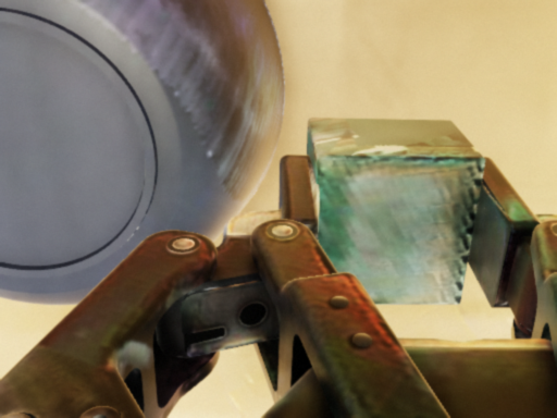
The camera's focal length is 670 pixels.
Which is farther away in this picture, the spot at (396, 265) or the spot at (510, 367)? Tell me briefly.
That would be the spot at (396, 265).

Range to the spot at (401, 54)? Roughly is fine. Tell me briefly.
The camera is 10 in from the spot at (401, 54).

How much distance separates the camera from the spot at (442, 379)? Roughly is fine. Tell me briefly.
About 4 in.

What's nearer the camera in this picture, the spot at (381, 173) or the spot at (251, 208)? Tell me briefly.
The closer one is the spot at (381, 173).

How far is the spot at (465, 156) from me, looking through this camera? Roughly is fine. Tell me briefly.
6 in or so.

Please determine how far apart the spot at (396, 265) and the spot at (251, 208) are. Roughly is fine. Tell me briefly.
Roughly 5 in in a straight line.

